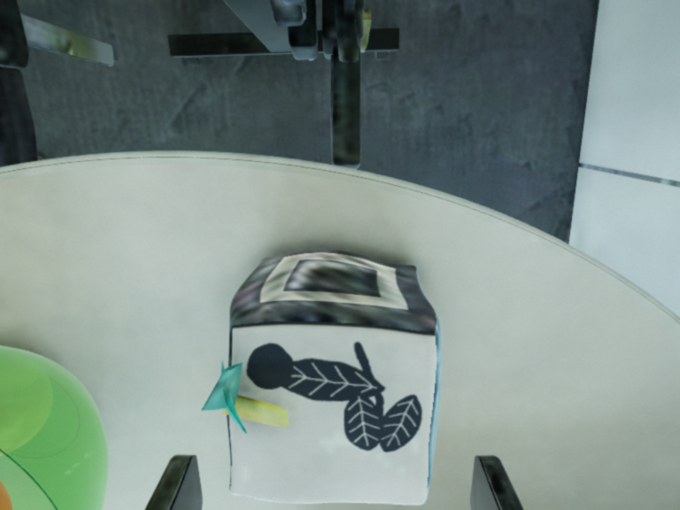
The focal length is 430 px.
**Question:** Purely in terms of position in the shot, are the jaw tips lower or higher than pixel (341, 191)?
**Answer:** lower

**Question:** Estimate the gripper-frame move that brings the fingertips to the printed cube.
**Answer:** right 0.1 centimetres / up 2.8 centimetres / forward 1.4 centimetres

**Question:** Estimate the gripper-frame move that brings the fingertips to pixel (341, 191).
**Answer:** right 0.2 centimetres / up 7.4 centimetres / forward 9.4 centimetres

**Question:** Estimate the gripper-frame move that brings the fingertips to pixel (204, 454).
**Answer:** left 8.2 centimetres / down 8.8 centimetres / forward 9.5 centimetres

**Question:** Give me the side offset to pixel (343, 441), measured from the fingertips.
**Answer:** right 0.3 centimetres

